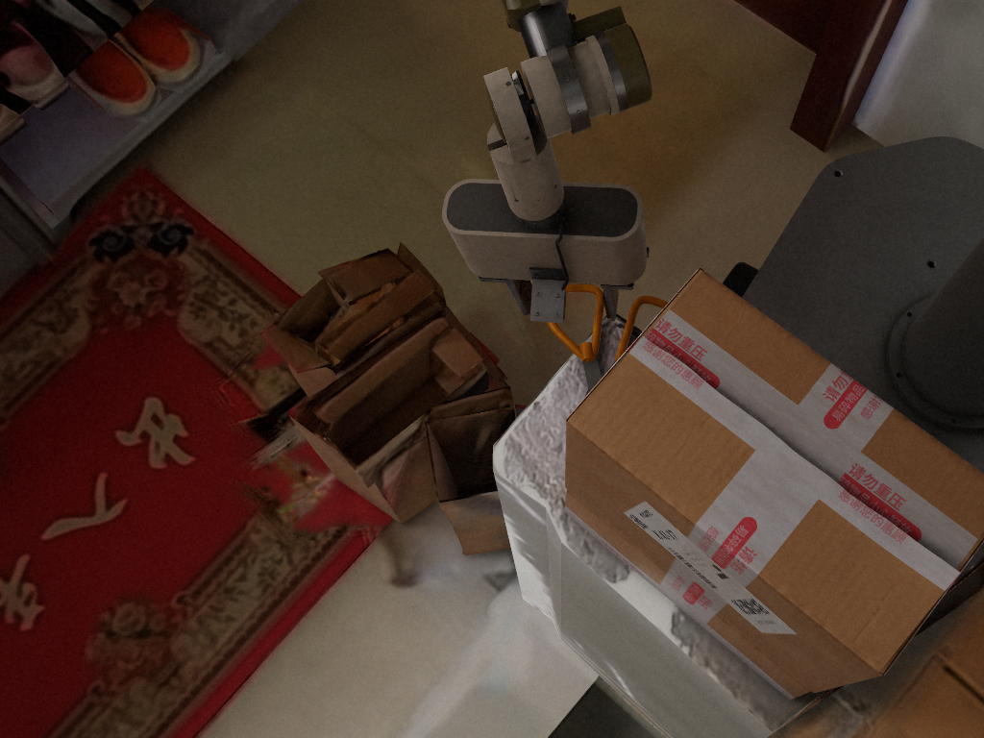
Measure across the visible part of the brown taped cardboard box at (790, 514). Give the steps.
Physical size ≈ 24.3 cm
Edge pixels: (603, 376), (928, 617)
Size in pixels = sqrt((928 - 603)^2 + (617 - 376)^2) = 405 px
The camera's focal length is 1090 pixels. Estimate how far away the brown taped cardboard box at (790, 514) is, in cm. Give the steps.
Depth = focal length * physical size / size in pixels = 1090 * 24.3 / 405 = 65.4 cm
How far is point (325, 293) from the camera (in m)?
1.59
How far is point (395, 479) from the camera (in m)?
1.58
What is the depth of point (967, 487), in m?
0.68
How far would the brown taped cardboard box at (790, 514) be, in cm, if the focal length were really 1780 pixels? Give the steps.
Depth = focal length * physical size / size in pixels = 1780 * 24.3 / 405 = 106.8 cm
